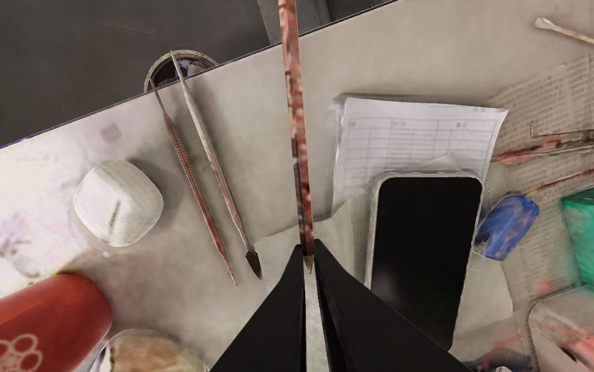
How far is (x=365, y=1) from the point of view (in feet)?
1.964

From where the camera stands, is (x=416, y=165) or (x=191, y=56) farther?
(x=191, y=56)

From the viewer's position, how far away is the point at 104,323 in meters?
0.167

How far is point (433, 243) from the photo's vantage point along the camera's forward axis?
15.0 cm

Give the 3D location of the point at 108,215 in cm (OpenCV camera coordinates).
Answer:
(-11.9, 1.8, 13.7)

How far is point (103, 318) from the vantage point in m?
0.166

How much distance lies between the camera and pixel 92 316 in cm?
15.7

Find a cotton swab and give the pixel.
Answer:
(546, 23)

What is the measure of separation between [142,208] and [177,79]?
27.17 inches

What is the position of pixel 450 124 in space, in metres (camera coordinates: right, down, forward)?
(0.102, -0.040, 0.142)

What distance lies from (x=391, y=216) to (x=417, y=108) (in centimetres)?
7.2

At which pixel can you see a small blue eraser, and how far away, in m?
(520,216), 0.146 m

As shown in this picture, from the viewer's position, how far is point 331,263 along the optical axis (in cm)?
7.9

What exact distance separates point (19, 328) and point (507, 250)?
30.9cm

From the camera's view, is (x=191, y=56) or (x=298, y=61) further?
(x=191, y=56)

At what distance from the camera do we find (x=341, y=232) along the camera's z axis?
5.89 inches

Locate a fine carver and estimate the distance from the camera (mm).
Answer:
[204, 206], 155 mm

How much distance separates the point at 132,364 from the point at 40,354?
2.46 inches

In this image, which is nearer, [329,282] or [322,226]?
[329,282]

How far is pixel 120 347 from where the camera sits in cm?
16.7
